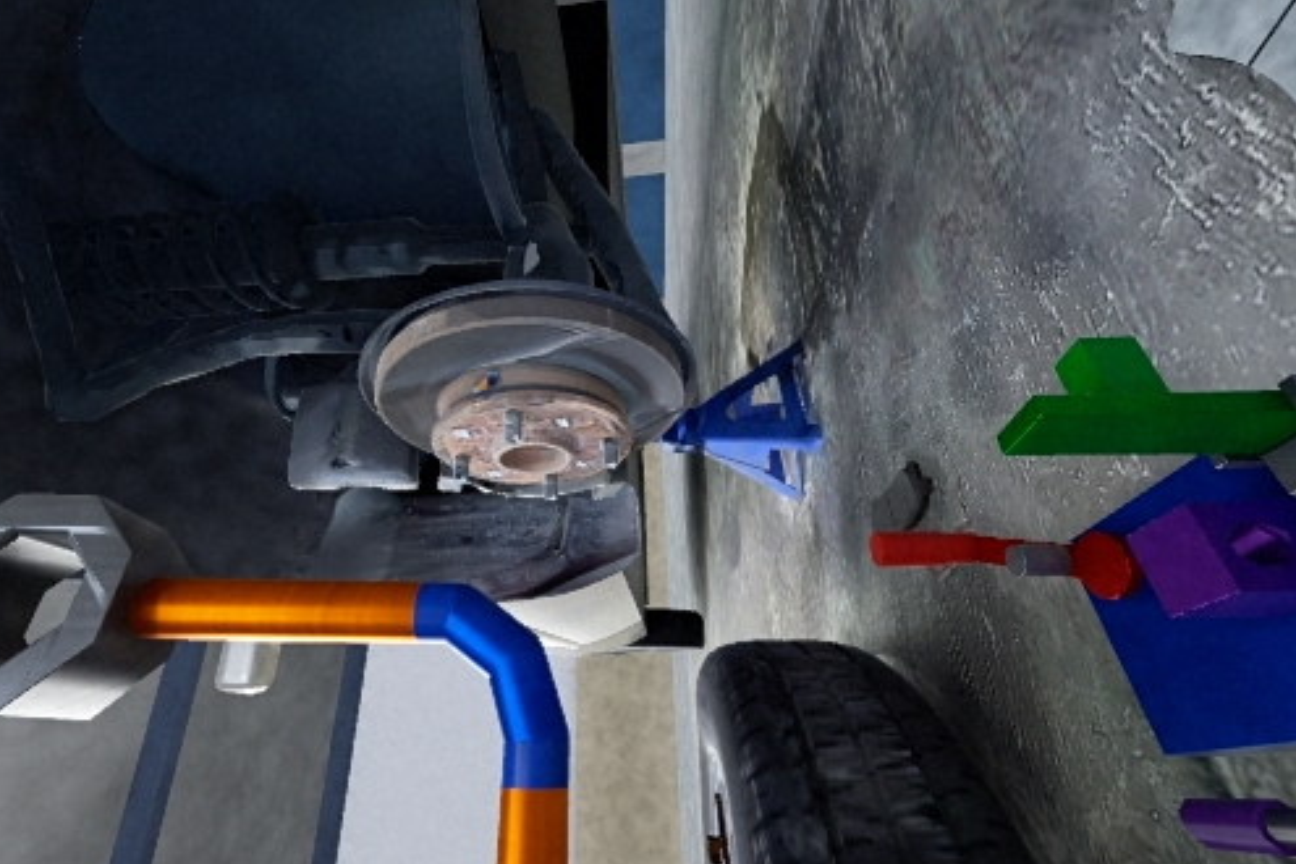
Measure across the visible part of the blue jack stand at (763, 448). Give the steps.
Actual span: about 21.8 cm
Edge pixels: (724, 387), (797, 502)
Span in pixels = sqrt((797 - 724)^2 + (502 - 387)^2) = 136 px
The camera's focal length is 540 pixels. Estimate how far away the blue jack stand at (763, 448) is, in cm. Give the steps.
Depth = focal length * actual span / span in pixels = 540 * 21.8 / 136 = 86.6 cm
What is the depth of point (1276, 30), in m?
0.182
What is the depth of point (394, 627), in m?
0.070
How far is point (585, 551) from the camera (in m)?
0.760
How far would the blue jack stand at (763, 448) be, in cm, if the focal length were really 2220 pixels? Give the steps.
Depth = focal length * actual span / span in pixels = 2220 * 21.8 / 136 = 355.9 cm
